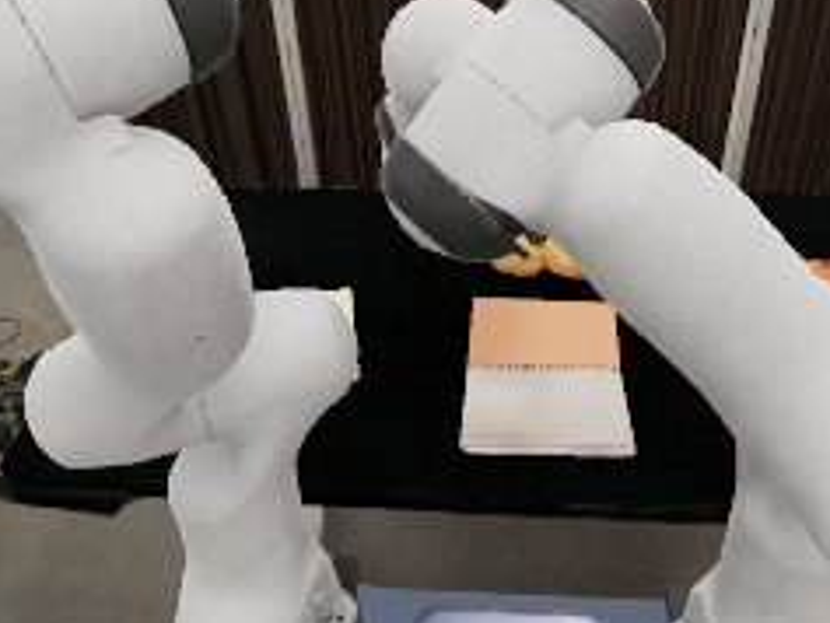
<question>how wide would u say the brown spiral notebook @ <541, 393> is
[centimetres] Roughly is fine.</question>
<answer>21 centimetres</answer>
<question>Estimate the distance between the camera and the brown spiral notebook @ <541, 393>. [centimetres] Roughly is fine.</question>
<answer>111 centimetres</answer>
